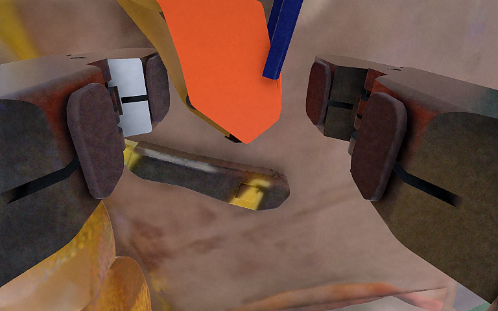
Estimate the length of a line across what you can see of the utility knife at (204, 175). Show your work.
True size ≈ 3.0 cm
Edge pixels: (201, 193), (209, 156)
Apparent size = √((209 − 201)² + (193 − 156)²) = 38 px
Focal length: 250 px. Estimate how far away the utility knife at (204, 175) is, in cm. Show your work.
Distance = focal length × true size / apparent size = 250 × 3.0 / 38 = 19.7 cm
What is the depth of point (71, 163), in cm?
6.1
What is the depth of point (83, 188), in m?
0.062
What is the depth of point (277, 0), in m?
0.147
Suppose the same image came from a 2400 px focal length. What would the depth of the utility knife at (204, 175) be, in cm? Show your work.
Distance = focal length × true size / apparent size = 2400 × 3.0 / 38 = 189.5 cm
